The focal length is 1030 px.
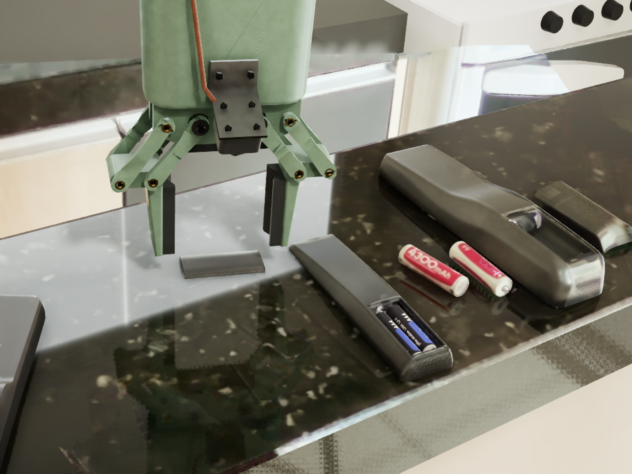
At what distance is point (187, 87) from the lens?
58.1 centimetres

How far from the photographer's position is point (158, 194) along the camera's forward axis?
0.625m

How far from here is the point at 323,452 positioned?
0.565m

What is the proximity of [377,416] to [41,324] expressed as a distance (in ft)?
0.668

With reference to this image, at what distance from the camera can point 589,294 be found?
678 mm

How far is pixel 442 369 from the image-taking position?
1.989 feet

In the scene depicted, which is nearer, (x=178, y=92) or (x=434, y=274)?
(x=178, y=92)

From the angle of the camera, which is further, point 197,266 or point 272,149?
point 197,266

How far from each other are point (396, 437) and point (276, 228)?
0.155m

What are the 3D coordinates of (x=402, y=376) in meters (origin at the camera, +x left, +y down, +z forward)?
(-0.050, 0.080, 0.594)

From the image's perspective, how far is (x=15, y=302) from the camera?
1.997 ft

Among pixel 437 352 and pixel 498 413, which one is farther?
pixel 498 413

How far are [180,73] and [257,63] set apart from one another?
43 millimetres

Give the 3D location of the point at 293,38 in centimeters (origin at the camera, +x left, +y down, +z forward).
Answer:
(1.3, -11.2, 58.1)

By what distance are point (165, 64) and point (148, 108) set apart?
0.054 m

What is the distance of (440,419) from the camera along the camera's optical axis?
0.618 meters

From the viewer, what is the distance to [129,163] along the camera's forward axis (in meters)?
0.604
